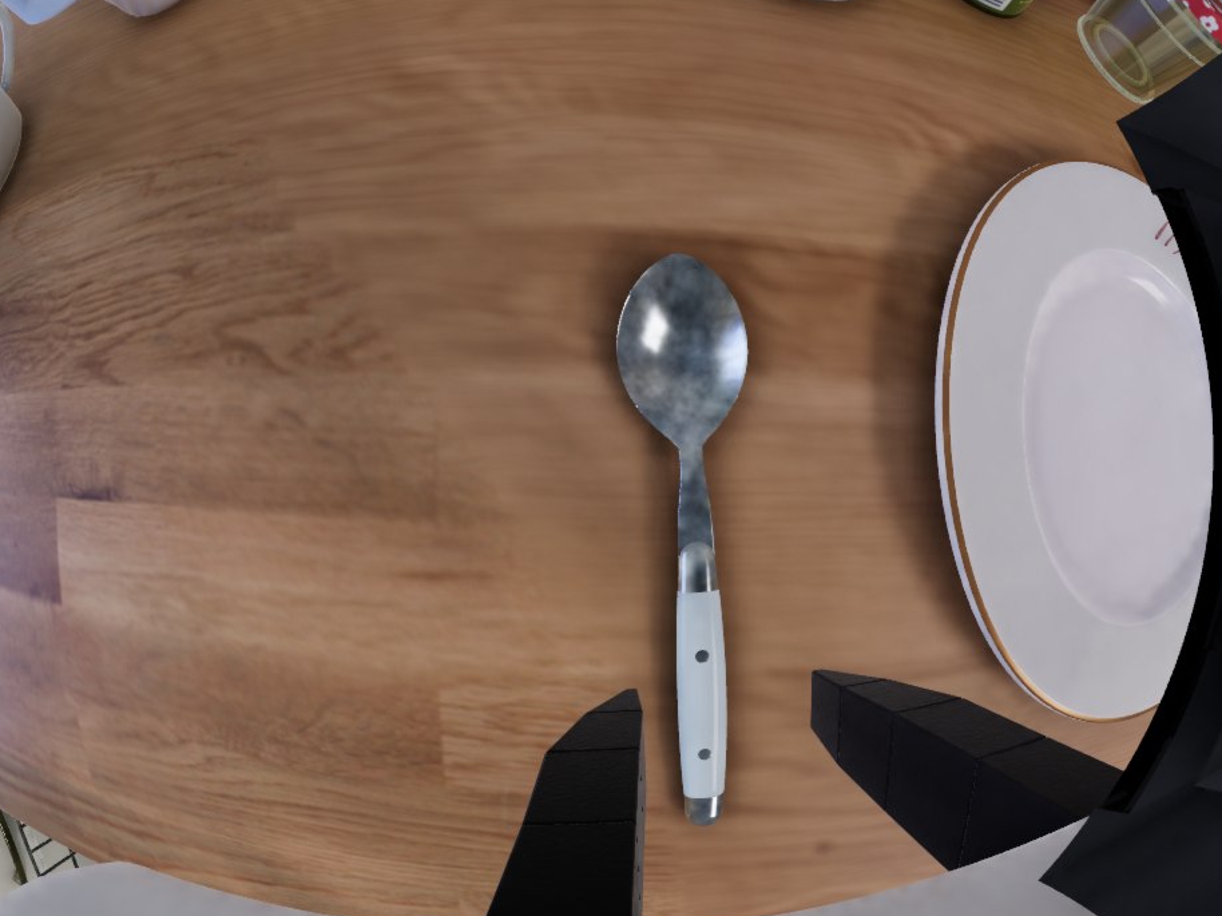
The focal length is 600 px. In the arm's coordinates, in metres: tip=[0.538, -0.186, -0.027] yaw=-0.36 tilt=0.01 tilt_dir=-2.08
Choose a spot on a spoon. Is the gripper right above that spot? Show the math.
Spoon: pixel (682, 367)
Spot straight below the gripper: (705, 671)
Offset right in the picture ~ -0.001 m
Offset up in the picture ~ 0.098 m
Picture right, in the arm's axes = (cos(yaw), sin(yaw)) = (cos(-0.36), sin(-0.36)) = (0.936, -0.352)
Picture up, in the arm's axes = (-sin(yaw), cos(yaw)) = (0.352, 0.936)
Move = offset right * picture right + offset up * picture up = -0.001 * (0.936, -0.352) + 0.098 * (0.352, 0.936) = (0.034, 0.092) m
Target = tip + move = (0.538, -0.186) + (0.034, 0.092) = (0.572, -0.094) m
Distance to move = sqrt(0.034**2 + 0.092**2) = 0.098 m
Lined up (within 0.02 m)? 0.098 >= 0.02, so no
